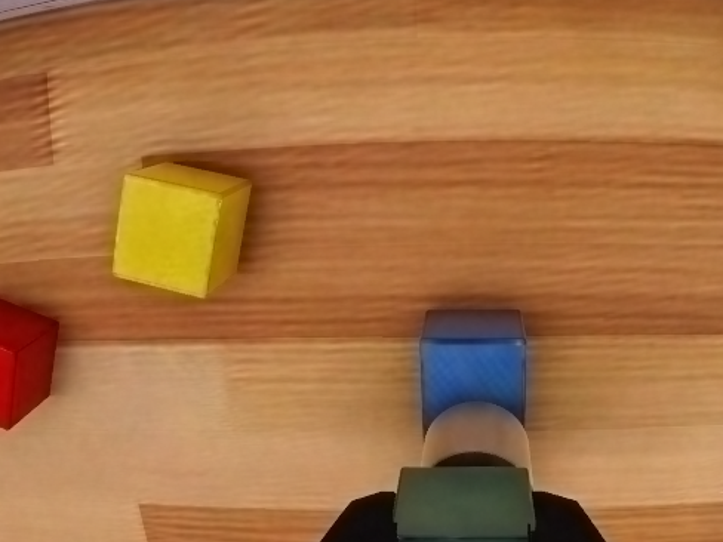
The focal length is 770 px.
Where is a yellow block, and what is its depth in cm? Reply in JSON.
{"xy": [199, 224], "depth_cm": 19.0}
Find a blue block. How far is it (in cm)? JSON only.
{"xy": [461, 363], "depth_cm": 20.4}
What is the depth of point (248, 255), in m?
0.223
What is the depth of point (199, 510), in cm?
25.3
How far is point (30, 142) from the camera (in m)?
0.210
